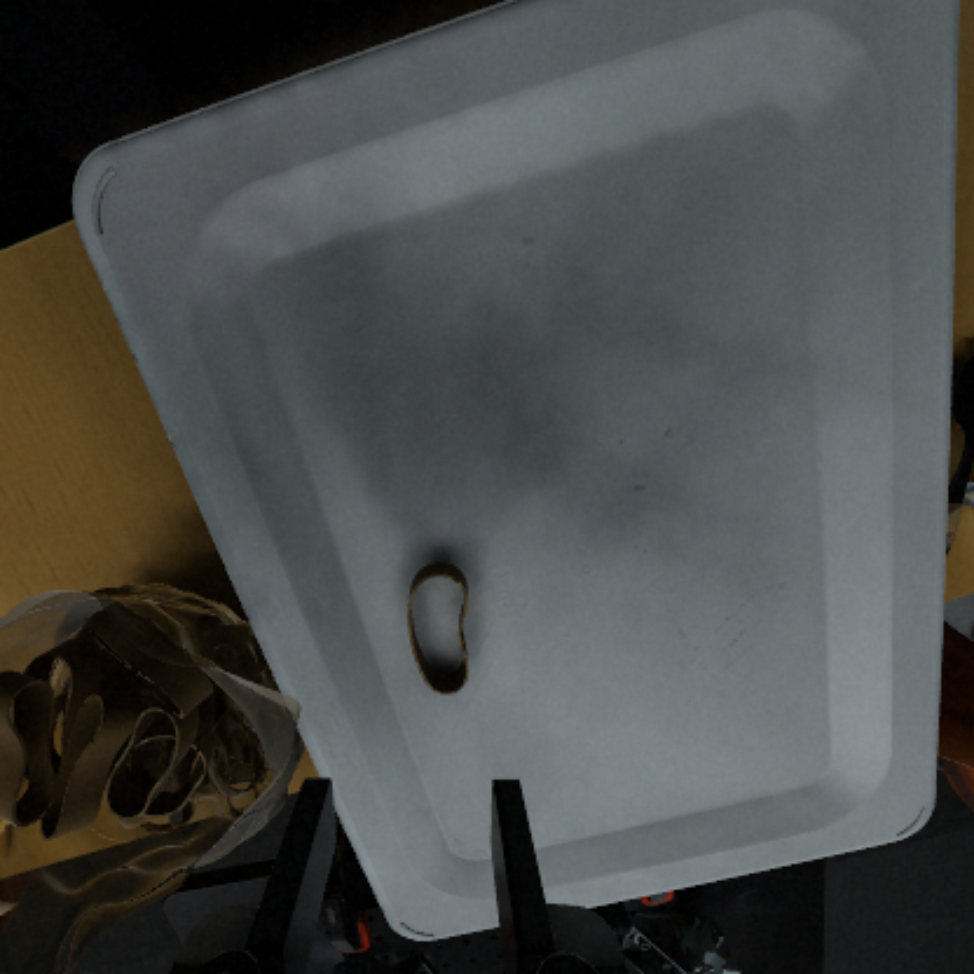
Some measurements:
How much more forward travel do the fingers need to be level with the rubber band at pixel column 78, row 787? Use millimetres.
Around 42 mm

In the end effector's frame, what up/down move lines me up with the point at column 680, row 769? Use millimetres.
Down: 63 mm

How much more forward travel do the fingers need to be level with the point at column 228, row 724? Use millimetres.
Around 98 mm

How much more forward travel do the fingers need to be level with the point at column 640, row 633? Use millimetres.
Around 76 mm

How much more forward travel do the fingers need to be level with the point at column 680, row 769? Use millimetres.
Around 78 mm

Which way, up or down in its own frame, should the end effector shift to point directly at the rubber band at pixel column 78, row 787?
Down

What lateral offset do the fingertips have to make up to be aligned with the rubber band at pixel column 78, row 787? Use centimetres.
Left: 12.6 cm

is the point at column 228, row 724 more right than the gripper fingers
No

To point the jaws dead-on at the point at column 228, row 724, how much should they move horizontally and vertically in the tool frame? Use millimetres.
Left: 99 mm, then down: 56 mm

